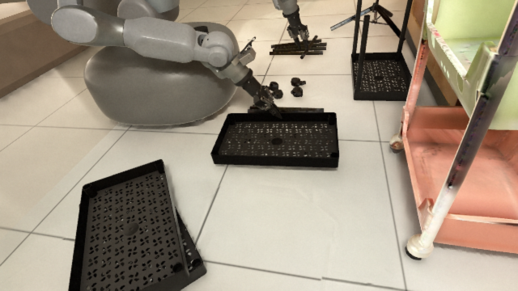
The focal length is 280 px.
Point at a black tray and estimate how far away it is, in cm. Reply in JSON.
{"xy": [261, 160], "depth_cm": 77.9}
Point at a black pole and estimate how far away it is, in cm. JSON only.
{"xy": [364, 33], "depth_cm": 88.8}
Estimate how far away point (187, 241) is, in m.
0.66
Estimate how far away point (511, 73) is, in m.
0.29
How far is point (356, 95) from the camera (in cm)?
103.0
